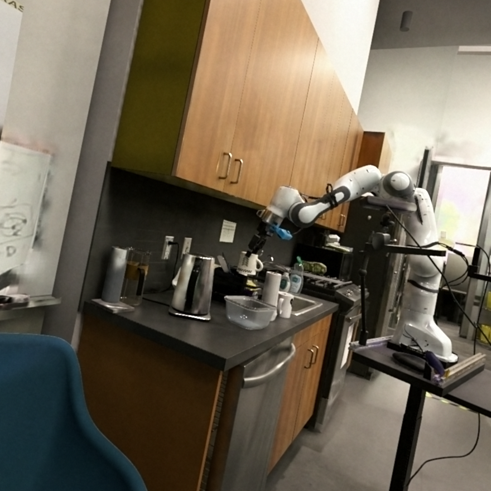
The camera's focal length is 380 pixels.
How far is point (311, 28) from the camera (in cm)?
213.9
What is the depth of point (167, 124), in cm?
130.9
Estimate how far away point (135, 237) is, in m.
1.609
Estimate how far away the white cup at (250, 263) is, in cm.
161.5
